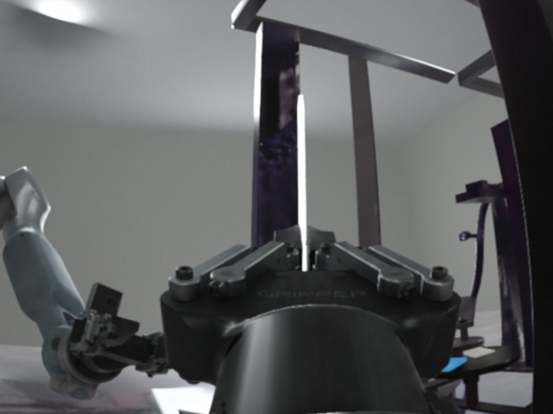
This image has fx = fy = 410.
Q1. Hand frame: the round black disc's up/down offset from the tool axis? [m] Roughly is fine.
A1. down 0.20 m

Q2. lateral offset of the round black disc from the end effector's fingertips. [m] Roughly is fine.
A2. right 0.19 m

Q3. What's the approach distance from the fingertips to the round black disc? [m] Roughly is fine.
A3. approximately 0.12 m

